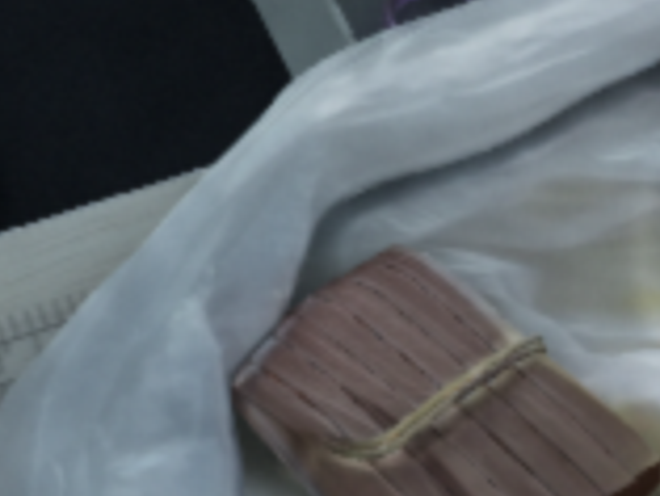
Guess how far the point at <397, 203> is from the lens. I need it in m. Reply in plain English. 0.506 meters, roughly.
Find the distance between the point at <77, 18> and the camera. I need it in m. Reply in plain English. Maybe 1.142 meters.
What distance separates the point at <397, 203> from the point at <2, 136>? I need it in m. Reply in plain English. approx 0.614 meters
